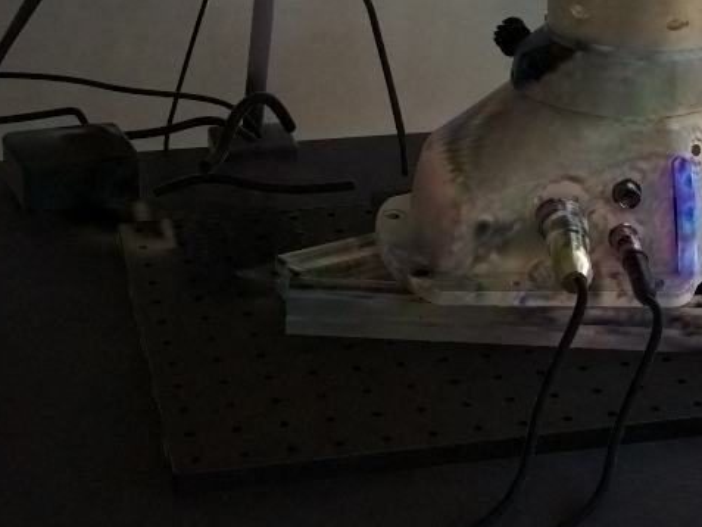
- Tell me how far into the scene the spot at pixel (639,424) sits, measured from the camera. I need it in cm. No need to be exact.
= 101
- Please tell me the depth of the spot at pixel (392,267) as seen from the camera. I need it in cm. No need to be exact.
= 111
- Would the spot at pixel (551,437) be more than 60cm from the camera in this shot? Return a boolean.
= True
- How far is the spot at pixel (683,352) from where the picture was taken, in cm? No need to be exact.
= 108
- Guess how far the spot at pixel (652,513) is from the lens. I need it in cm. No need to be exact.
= 96
